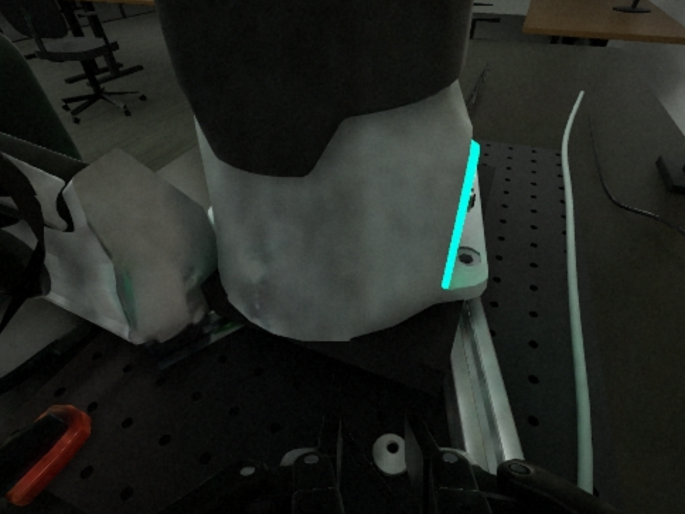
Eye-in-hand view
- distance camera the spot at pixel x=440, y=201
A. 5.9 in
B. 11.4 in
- A
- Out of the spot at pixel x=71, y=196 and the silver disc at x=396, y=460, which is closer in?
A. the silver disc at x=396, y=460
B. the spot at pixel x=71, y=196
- B
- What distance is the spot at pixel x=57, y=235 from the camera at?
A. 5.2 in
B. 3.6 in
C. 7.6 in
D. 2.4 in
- C
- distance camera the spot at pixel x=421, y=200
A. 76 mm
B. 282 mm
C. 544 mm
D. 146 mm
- D
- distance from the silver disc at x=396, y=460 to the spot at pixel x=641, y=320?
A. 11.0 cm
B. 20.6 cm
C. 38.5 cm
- B
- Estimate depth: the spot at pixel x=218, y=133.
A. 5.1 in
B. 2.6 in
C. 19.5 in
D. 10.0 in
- A
